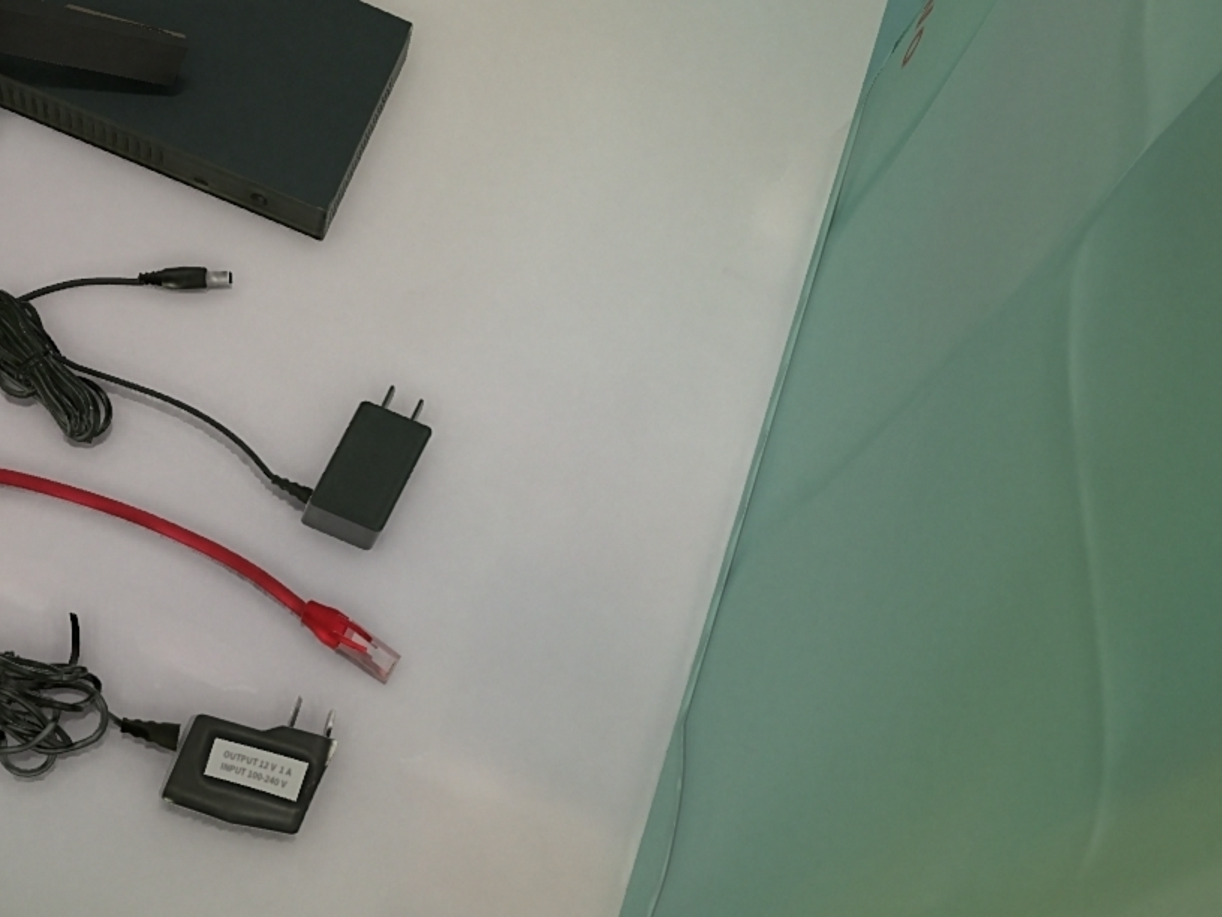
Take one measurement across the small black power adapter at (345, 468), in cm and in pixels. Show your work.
True size ≈ 5.3 cm
Edges: (315, 528), (378, 405)
Size in pixels = sqrt((378 - 315)^2 + (528 - 405)^2) = 138 px
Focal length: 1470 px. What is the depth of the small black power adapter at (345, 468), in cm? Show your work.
Distance = focal length * true size / size in pixels = 1470 * 5.3 / 138 = 56.5 cm
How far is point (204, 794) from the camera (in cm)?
51.2
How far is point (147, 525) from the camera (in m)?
0.557
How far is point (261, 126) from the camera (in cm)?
59.5
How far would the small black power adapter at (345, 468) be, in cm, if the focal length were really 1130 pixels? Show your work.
Distance = focal length * true size / size in pixels = 1130 * 5.3 / 138 = 43.4 cm
